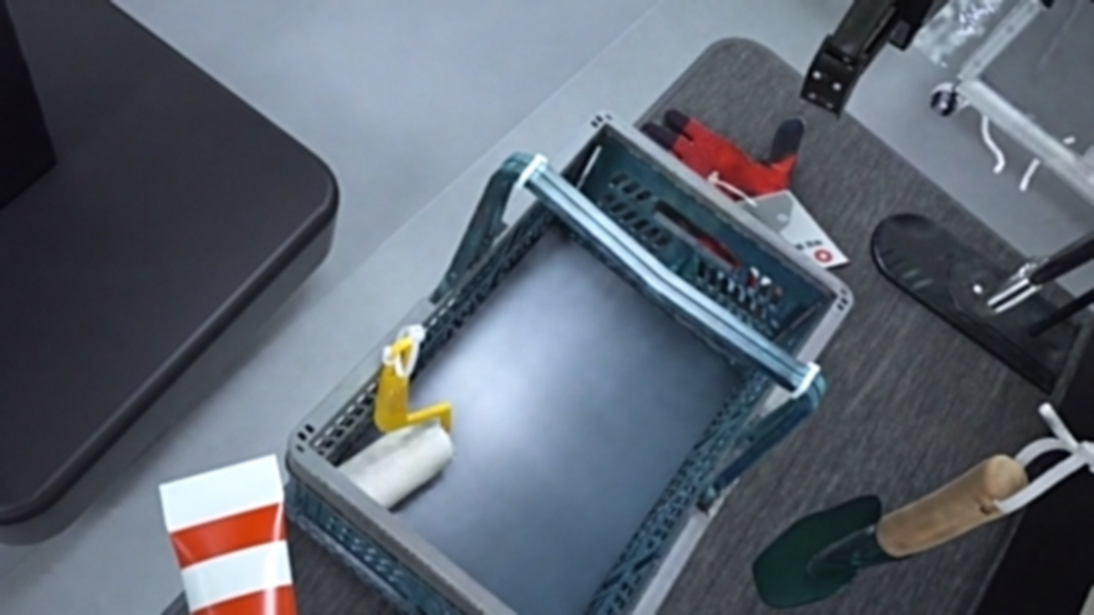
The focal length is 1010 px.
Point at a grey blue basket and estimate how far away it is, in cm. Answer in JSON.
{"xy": [554, 311], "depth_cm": 73.7}
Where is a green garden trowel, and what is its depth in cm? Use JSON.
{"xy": [822, 574], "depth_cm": 49.0}
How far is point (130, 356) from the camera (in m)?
1.132
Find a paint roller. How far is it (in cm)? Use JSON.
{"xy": [429, 447], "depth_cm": 63.3}
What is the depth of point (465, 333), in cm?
71.1
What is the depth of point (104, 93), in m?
1.251
